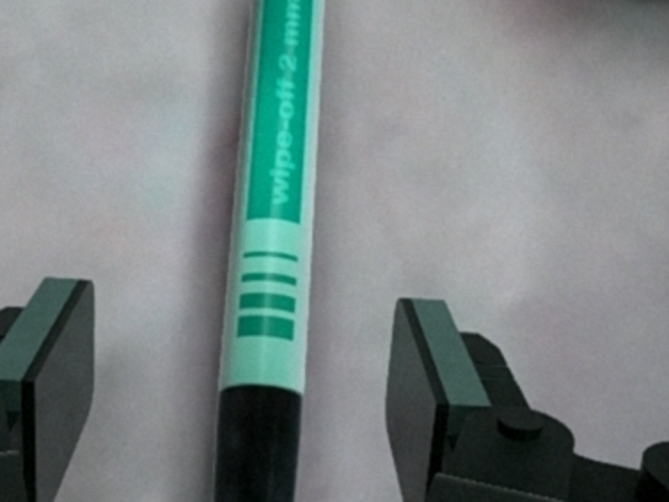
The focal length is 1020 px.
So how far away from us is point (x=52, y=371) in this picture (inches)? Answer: roughly 5 in
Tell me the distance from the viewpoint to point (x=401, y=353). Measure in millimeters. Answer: roughly 148 mm
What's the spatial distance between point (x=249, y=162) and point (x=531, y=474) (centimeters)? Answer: roughly 11 cm
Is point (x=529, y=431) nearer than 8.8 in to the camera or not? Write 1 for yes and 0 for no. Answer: 1
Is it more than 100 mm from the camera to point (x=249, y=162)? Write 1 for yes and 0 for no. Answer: 1
